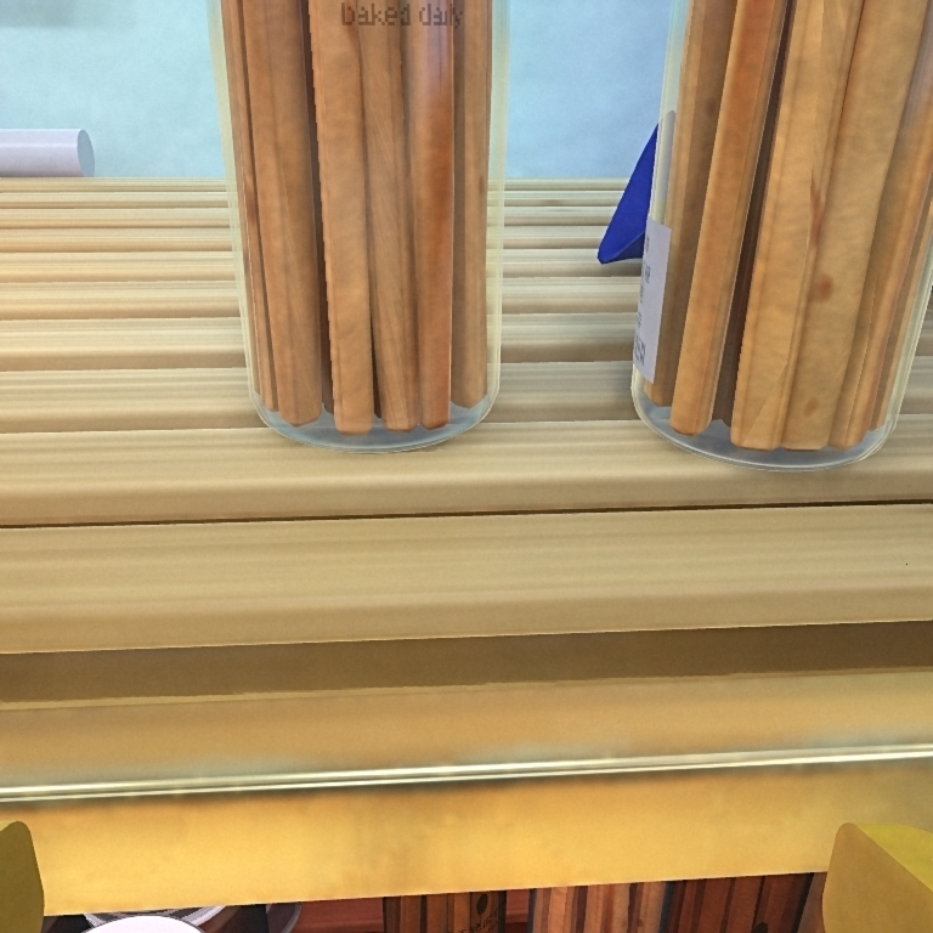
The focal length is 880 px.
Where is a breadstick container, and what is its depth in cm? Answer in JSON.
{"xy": [361, 287], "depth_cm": 15.3}
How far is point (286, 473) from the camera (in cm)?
16.6
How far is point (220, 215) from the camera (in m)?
0.364
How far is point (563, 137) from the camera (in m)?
0.488
